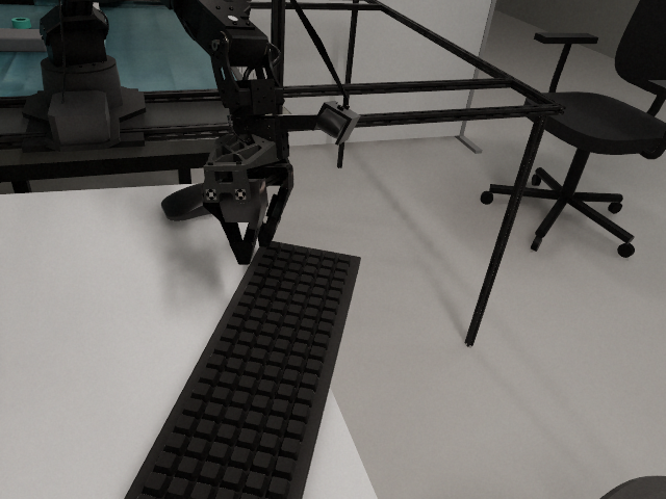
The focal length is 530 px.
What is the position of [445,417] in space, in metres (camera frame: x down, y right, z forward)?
(0.443, 0.298, 1.407)

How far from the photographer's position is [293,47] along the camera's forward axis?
237.3 cm

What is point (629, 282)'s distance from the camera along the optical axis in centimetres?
198.5

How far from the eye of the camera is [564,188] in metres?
2.224

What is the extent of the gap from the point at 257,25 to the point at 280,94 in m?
1.911

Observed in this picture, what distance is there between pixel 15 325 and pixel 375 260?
1471mm

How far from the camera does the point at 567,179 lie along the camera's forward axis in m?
2.201

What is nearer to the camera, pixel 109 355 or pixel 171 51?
pixel 109 355

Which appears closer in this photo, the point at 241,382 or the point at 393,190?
the point at 241,382

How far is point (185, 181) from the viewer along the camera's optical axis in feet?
7.307

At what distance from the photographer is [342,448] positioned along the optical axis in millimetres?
483

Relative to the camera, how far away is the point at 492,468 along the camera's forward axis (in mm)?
1295

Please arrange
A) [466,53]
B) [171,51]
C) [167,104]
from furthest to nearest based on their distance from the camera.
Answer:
[466,53] > [171,51] > [167,104]

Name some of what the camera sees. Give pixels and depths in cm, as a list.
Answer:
- keyboard [245, 391]: 50.6 cm

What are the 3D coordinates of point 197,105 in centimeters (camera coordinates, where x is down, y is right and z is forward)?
(-29.4, -27.7, 108.7)

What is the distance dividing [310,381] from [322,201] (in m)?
1.786

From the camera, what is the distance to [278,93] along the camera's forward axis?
1.800ft

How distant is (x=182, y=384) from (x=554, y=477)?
1.106 m
